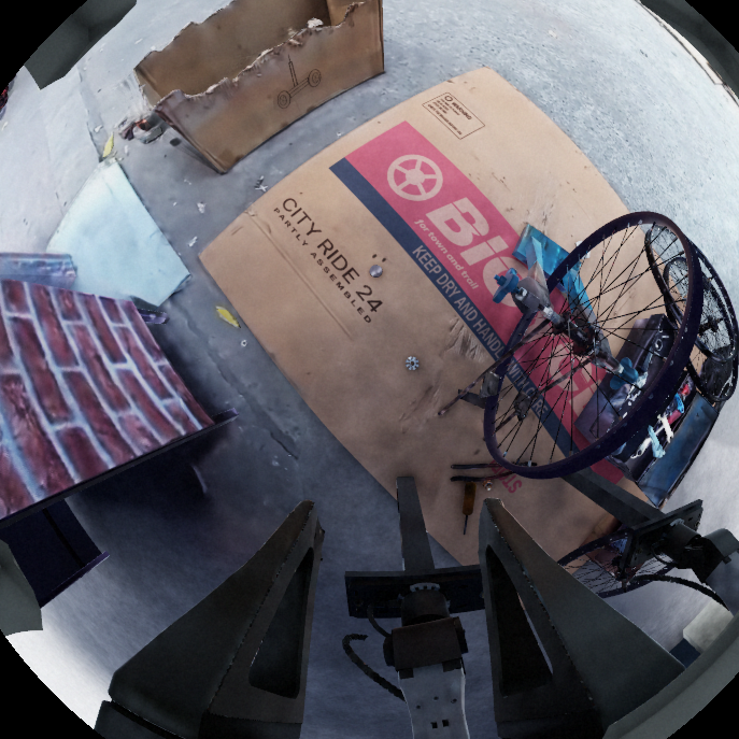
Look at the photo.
estimated depth of the pale sheet at (111,256) - 78.3 centimetres
estimated 3D distance, the pale sheet at (111,256) to the black bicycle wheel at (702,349) - 181.1 centimetres
depth reading for the spot at pixel (373,43) - 59.3 centimetres
the spot at pixel (452,475) depth (from camera) - 79.0 centimetres
the empty brown cardboard box at (279,19) depth estimate - 55.1 centimetres
the spot at pixel (515,139) camera distance - 72.2 centimetres
range the blue wheel stand at (551,268) to the empty brown cardboard box at (279,19) - 113.9 centimetres
